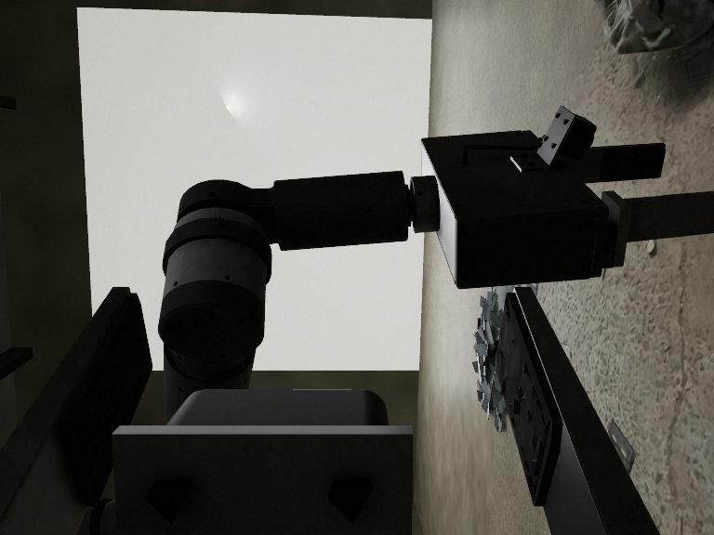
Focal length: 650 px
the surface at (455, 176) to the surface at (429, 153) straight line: 5.2 cm
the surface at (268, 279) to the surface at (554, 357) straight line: 29.4 cm
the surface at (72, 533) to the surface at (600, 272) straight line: 31.4 cm
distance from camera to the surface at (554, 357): 13.3 cm
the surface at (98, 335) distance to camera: 14.0 cm
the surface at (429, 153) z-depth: 45.3 cm
